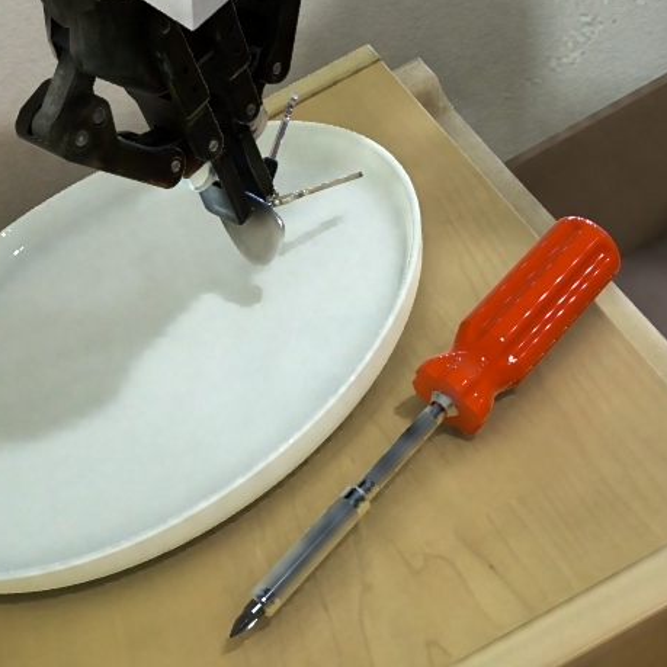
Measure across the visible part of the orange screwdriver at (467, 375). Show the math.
Real size: about 18.4 cm
Edges: (237, 634), (600, 228)
Apparent size = sqrt((600 - 237)^2 + (634 - 228)^2) = 545 px
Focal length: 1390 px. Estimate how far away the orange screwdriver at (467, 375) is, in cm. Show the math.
Distance from the camera = focal length * real size / apparent size = 1390 * 18.4 / 545 = 46.9 cm
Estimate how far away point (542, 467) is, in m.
0.45
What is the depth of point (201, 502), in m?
0.47
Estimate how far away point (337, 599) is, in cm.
43.7
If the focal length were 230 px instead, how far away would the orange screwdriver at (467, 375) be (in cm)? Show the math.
Distance from the camera = focal length * real size / apparent size = 230 * 18.4 / 545 = 7.8 cm
